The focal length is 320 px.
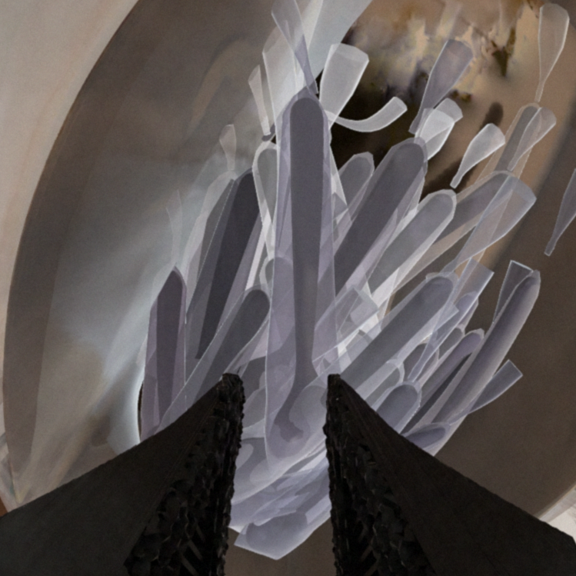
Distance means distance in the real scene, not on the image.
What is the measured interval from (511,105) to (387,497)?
0.226 metres

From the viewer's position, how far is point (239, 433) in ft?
0.293

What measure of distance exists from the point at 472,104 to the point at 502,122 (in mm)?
25

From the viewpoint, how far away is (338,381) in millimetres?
81

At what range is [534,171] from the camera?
164 mm

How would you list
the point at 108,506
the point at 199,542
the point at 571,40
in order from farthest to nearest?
the point at 571,40 → the point at 199,542 → the point at 108,506

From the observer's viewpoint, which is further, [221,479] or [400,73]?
[400,73]

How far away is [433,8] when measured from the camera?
0.133 m

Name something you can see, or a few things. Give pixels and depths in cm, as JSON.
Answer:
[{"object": "wrapped spoon", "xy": [308, 222], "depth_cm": 10.0}]

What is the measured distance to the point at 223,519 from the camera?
6.3 cm

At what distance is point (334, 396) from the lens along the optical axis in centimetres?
8.0

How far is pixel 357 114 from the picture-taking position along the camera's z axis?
161mm

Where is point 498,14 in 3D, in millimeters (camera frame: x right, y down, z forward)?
(142, -181, 128)

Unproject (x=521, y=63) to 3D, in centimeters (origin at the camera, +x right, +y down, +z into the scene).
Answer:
(15.8, -14.8, 13.9)

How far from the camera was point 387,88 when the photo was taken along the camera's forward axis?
155 mm

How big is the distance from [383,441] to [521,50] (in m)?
0.247

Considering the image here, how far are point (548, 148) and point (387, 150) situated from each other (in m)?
0.125

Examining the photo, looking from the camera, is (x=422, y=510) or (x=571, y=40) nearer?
(x=422, y=510)
